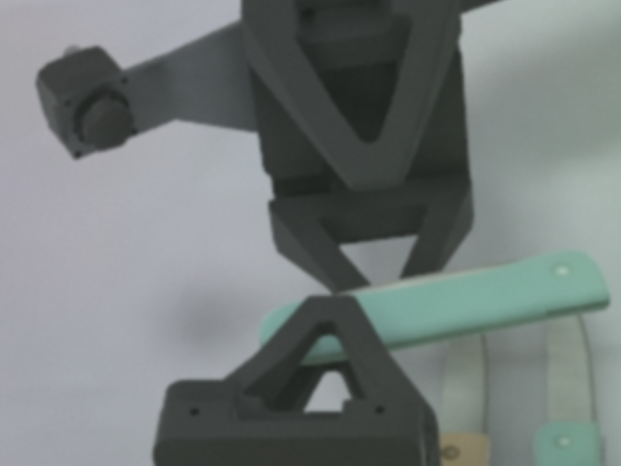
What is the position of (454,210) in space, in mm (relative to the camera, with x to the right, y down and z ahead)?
(47, -7, 646)

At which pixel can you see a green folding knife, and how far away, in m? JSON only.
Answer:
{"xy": [525, 290], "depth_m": 0.573}

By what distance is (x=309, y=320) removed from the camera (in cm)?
56.4

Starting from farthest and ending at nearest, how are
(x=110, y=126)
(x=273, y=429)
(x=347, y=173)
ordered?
1. (x=110, y=126)
2. (x=347, y=173)
3. (x=273, y=429)

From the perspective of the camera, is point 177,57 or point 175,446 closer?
point 175,446

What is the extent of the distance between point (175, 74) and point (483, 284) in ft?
0.477

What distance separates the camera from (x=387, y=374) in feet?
1.740

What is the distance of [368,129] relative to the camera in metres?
0.676

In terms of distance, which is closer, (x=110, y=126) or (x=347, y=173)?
(x=347, y=173)

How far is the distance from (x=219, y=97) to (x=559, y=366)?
0.159 meters

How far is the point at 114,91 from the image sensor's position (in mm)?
658

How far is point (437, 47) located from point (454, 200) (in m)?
0.070

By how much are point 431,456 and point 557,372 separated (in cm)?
22.3

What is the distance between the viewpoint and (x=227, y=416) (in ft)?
1.568

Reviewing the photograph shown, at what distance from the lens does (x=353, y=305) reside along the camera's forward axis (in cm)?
56.9

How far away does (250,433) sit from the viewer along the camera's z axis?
47.3 centimetres

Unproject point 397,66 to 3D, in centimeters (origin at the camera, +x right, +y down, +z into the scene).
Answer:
(2.8, -5.5, 65.1)

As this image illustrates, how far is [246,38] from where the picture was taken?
61.5 centimetres
